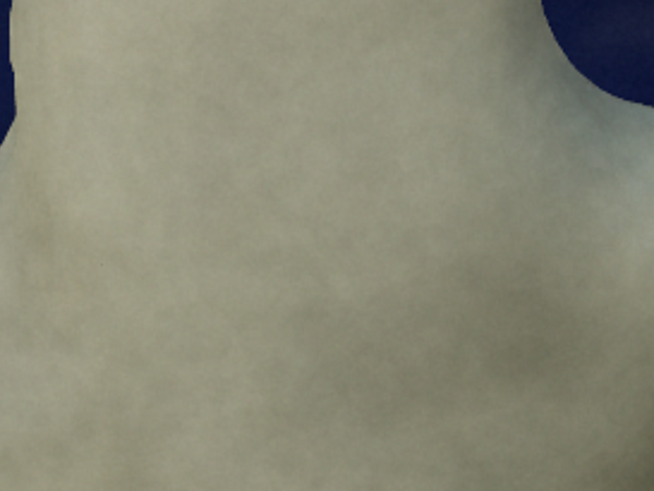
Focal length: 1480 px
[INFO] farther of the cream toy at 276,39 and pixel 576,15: Pixel 576,15.
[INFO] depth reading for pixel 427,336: 80 mm.
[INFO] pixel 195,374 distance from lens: 79 mm.
